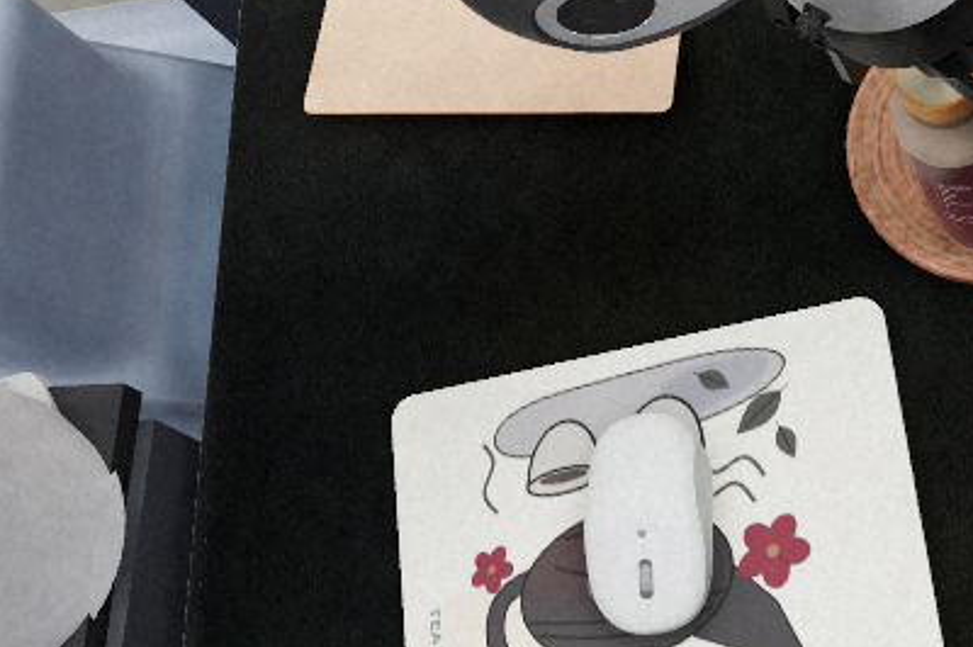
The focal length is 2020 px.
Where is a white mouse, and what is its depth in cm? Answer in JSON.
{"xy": [672, 575], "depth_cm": 95.0}
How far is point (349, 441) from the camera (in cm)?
105.4
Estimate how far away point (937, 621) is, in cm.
92.9
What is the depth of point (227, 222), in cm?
112.8
